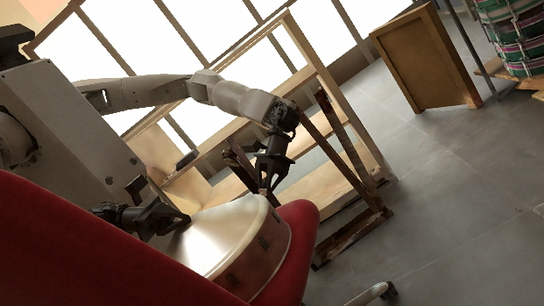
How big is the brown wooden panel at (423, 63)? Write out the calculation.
Real size ≈ 51.4 cm
Endpoints: (399, 16), (445, 106)
Size in the image = sqrt((445 - 399)^2 + (106 - 16)^2) = 101 px
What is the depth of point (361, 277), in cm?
124.4
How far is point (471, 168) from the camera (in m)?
1.34
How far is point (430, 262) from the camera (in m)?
1.10
